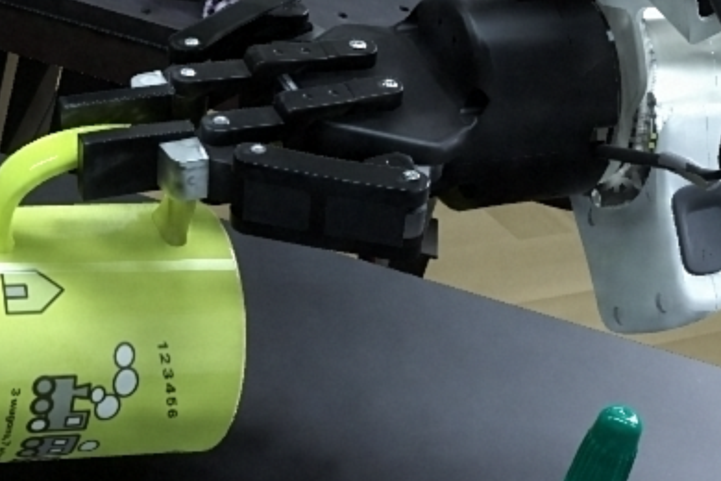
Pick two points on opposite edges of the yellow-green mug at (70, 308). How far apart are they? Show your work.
True size ≈ 10.8 cm
Edge pixels: (60, 131), (79, 456)
Size in pixels = sqrt((79 - 60)^2 + (456 - 131)^2) = 326 px
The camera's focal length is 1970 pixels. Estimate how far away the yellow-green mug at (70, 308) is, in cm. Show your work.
Distance from the camera = focal length * true size / size in pixels = 1970 * 10.8 / 326 = 65.3 cm
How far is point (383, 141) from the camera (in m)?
0.618
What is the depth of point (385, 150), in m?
0.618
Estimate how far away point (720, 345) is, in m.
2.442
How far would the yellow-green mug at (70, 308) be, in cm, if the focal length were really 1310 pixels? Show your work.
Distance from the camera = focal length * true size / size in pixels = 1310 * 10.8 / 326 = 43.4 cm
